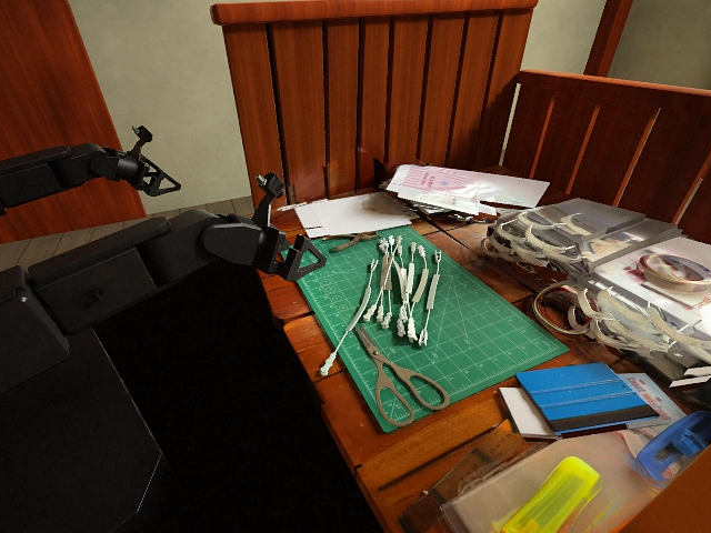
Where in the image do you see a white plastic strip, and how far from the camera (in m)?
(359, 312), 0.584 m

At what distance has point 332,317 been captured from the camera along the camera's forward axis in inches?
23.16

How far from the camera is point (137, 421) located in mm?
643

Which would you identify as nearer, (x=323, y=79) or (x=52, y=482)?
(x=52, y=482)

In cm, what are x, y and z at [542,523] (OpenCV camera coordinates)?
(16.6, 23.0, 33.8)

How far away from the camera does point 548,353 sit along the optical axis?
1.739 feet

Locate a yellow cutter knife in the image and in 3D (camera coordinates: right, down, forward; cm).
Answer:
[556, 498], at (18.7, 21.8, 35.5)

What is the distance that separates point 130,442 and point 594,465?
68.6 centimetres

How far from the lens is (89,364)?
2.455ft

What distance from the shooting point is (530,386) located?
18.73 inches

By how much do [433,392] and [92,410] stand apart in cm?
64.2

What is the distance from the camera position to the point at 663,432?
415 millimetres

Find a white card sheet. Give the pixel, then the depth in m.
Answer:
(389, 214), 0.878 m

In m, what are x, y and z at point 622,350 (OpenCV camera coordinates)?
(0.369, 0.117, 0.534)

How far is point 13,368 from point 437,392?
0.457 metres

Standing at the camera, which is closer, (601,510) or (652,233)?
(601,510)

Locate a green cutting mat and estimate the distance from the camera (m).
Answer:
(478, 347), 0.539 m

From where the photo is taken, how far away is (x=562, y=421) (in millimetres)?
437

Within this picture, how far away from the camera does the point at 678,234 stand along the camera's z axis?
2.373 ft

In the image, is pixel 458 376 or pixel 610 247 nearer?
pixel 458 376

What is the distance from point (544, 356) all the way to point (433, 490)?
0.840 ft

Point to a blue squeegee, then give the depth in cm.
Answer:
(610, 399), 46.3 cm
